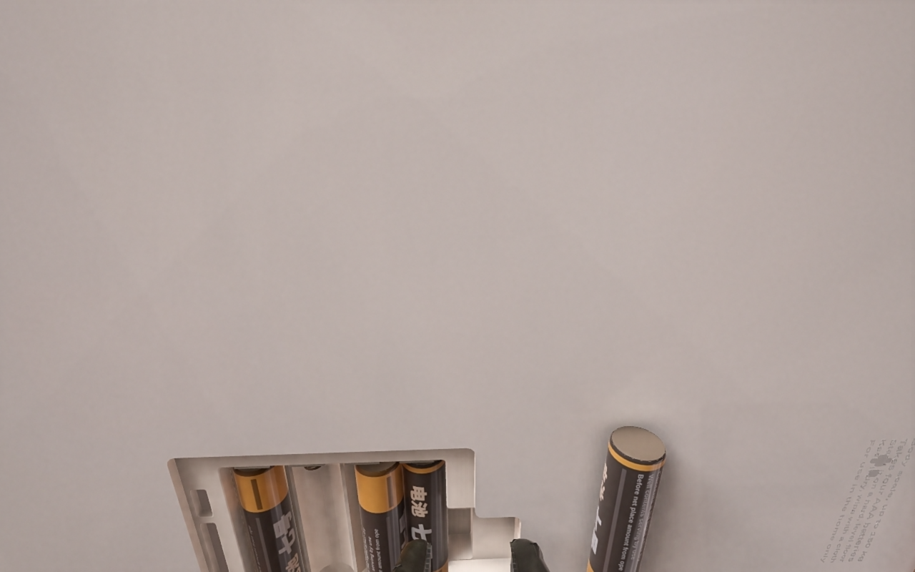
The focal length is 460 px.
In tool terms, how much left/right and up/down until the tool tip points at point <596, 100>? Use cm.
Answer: right by 1.8 cm / up by 8.5 cm
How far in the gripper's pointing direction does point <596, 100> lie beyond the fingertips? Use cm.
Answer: roughly 1.0 cm
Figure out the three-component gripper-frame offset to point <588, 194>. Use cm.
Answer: right by 1.8 cm / up by 7.1 cm / forward by 1.0 cm
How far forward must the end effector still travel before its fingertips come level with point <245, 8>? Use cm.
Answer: roughly 0.8 cm
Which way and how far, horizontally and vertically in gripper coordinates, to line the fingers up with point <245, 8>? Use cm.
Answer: left by 3.1 cm / up by 9.6 cm
